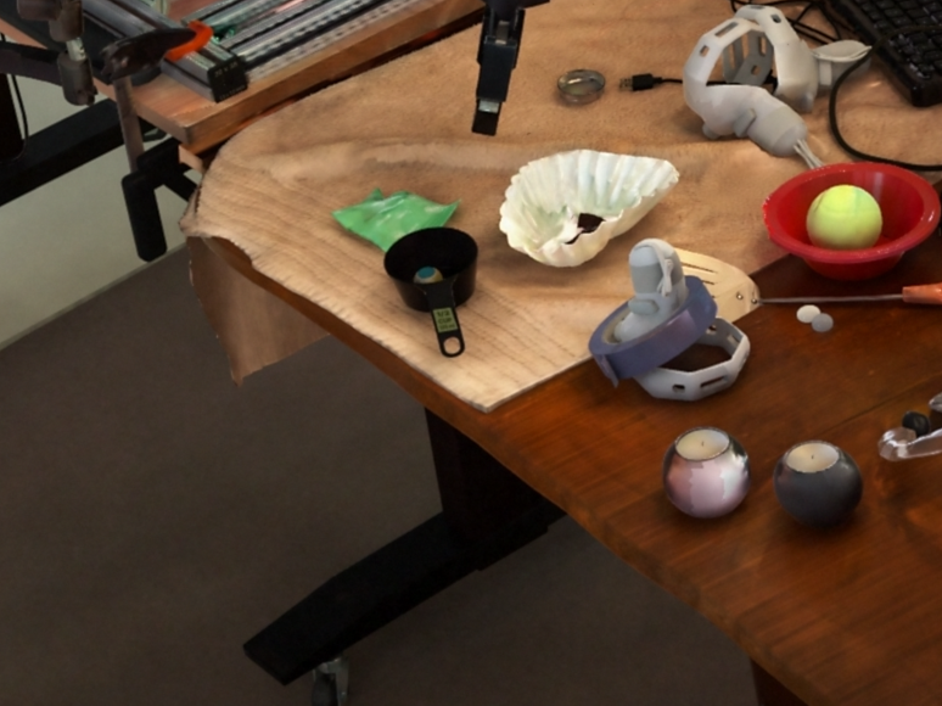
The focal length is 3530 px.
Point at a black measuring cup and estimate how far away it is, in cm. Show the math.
Location: (455, 255)
Edge pixels: (394, 286), (471, 294)
Size in the image = √((471 − 394)² + (294 − 286)²) = 77 px
True size ≈ 6.6 cm
Distance from the camera = focal length × true size ÷ size in the image = 3530 × 6.6 ÷ 77 = 302.6 cm
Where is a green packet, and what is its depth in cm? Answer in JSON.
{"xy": [398, 223], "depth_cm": 311.9}
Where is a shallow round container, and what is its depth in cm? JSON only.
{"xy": [578, 90], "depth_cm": 328.8}
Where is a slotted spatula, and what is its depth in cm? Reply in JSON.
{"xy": [728, 286], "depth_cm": 295.8}
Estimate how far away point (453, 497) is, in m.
3.876
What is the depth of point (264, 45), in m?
3.467
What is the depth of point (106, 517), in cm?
420.1
